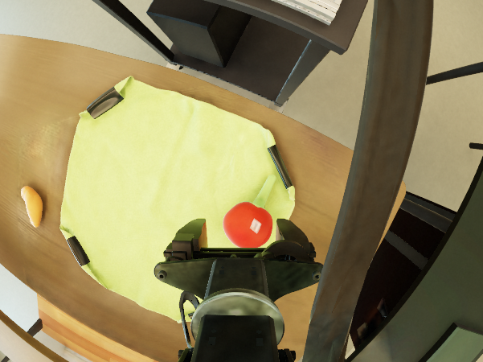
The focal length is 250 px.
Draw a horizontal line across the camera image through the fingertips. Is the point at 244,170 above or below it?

above

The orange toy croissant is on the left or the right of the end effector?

left

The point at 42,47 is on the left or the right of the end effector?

left

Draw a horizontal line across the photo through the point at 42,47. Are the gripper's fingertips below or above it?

below

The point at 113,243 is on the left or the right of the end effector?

left

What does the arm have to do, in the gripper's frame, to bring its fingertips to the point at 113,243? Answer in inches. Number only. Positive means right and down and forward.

-7.0, 2.3, 3.8

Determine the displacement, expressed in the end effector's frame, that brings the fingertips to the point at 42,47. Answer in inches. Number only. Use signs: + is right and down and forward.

-12.0, -9.5, 4.2

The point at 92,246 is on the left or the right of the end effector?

left

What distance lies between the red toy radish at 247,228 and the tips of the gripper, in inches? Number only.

1.7

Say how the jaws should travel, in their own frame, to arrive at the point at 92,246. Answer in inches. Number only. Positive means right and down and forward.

-8.5, 2.5, 3.8

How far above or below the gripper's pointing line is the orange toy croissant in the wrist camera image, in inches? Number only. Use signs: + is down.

-0.3

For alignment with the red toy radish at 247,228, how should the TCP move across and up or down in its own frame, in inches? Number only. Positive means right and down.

0.2, 0.4

